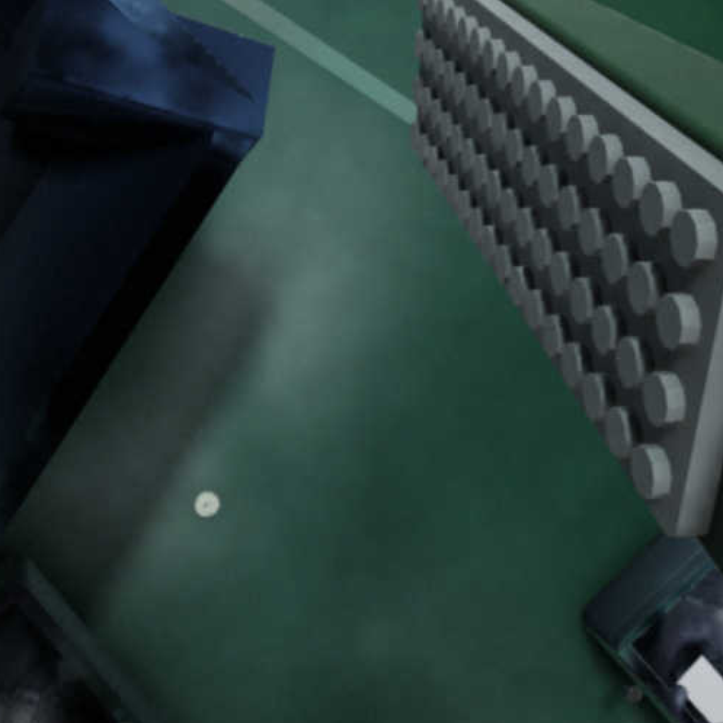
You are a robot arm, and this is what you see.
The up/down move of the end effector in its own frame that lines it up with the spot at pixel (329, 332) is 12.6 cm down.
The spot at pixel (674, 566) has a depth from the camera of 33.3 cm.
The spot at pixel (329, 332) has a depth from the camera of 31.9 cm.
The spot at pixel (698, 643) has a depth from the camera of 33.2 cm.
